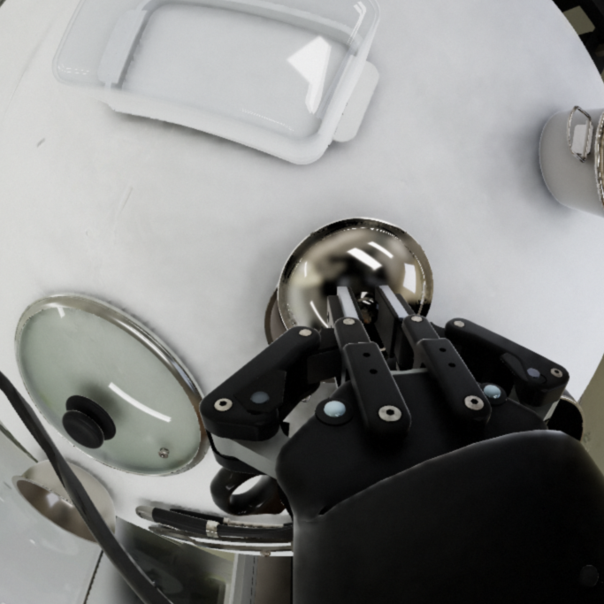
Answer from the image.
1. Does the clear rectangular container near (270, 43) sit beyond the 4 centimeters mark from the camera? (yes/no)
yes
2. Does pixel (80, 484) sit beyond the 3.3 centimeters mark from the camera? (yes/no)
yes
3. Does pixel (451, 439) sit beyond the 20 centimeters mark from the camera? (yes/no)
no
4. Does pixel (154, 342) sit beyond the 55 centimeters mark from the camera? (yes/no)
no
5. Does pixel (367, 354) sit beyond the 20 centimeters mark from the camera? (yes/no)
no
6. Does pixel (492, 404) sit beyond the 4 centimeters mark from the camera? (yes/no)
yes
